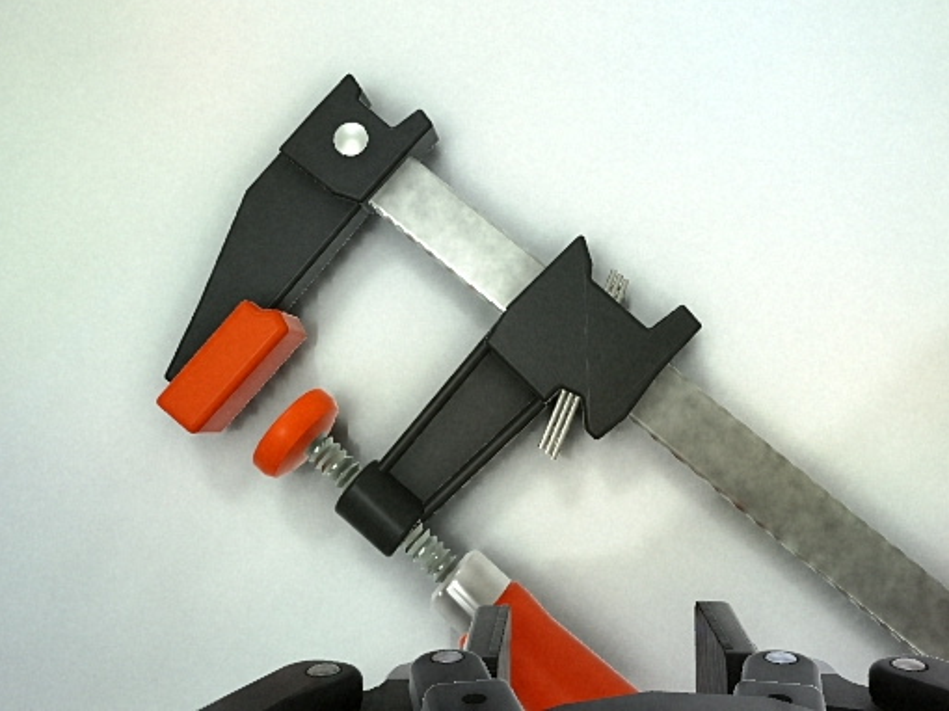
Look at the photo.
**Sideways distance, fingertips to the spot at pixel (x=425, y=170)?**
Left by 4.8 centimeters.

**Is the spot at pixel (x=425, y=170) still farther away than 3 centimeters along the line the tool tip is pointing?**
Yep.

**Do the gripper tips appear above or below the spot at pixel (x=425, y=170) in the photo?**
Below.

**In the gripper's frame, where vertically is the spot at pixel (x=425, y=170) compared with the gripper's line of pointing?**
Up by 11.5 centimeters.

